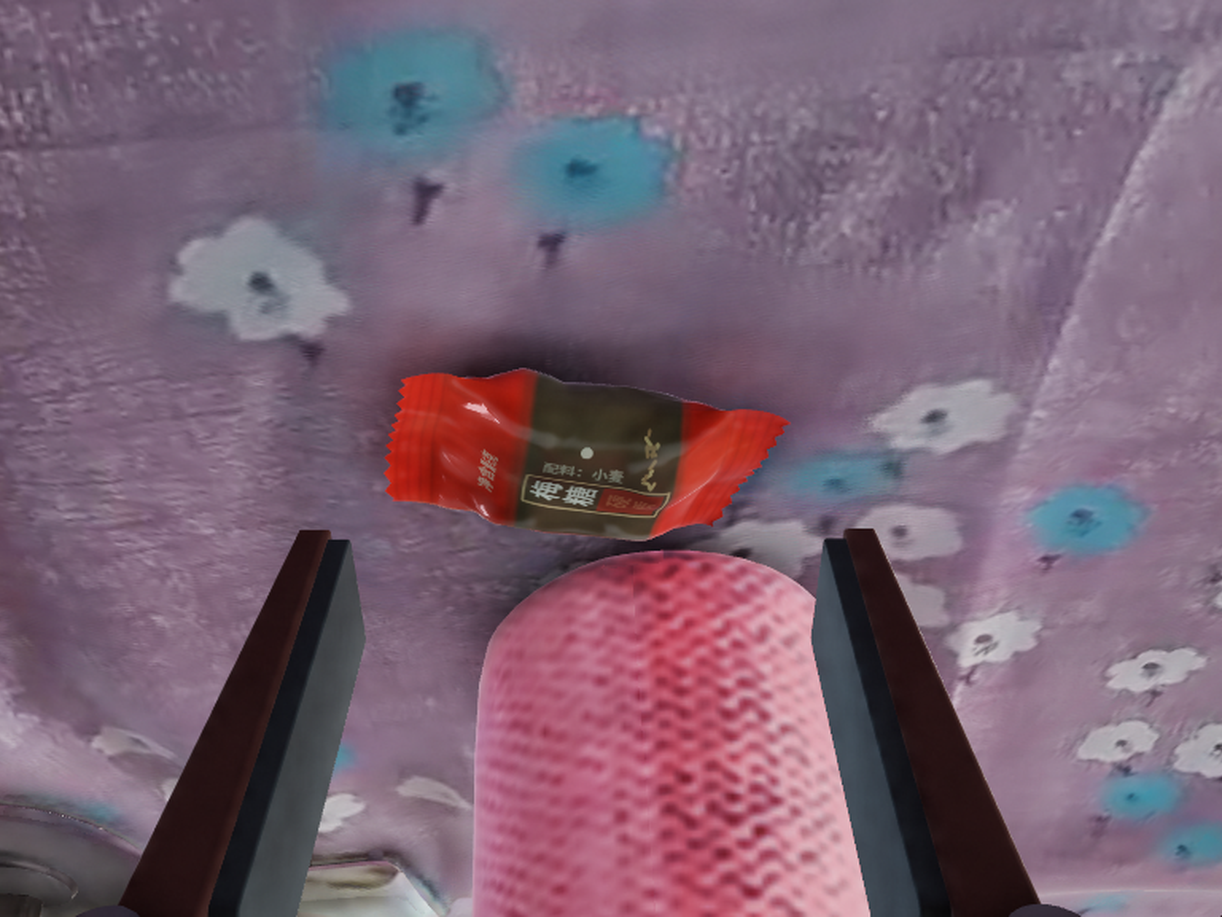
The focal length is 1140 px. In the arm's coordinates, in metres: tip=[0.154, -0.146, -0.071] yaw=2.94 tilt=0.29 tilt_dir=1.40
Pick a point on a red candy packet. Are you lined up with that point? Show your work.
Red candy packet: at (503, 452)
Where the gripper would land: (588, 455)
Gap right in the image ≈ -0.013 m
Gap up in the image ≈ 0.000 m
Image right, in the arm's axes = (cos(yaw), sin(yaw)) = (cos(2.94), sin(2.94)) = (-0.980, 0.200)
Image up, in the arm's axes = (-sin(yaw), cos(yaw)) = (-0.200, -0.980)
Move = gap right · image right + gap up · image up = -0.013 · (-0.980, 0.200) + 0.000 · (-0.200, -0.980) = (0.013, -0.003) m
Target = tip + move = (0.154, -0.146) + (0.013, -0.003) = (0.167, -0.149) m
Distance to move = √(0.013² + (-0.003)²) = 0.013 m
Lined up (within 0.02 m)? 0.013 < 0.02, so yes
